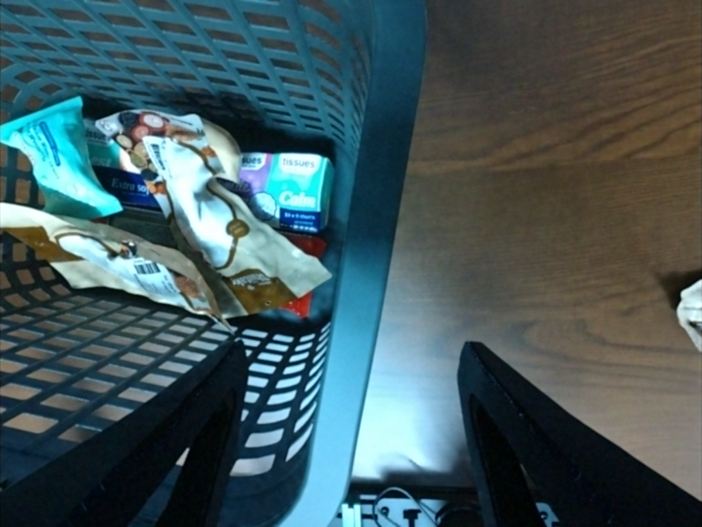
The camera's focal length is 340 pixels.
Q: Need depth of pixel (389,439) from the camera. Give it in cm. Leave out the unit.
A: 43.5
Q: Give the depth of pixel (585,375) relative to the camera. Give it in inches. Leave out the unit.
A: 15.8
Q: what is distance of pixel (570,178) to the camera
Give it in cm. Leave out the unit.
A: 38.4
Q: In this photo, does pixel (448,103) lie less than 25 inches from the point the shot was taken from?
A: yes
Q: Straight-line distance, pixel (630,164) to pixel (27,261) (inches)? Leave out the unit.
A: 27.2
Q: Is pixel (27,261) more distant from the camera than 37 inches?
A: no
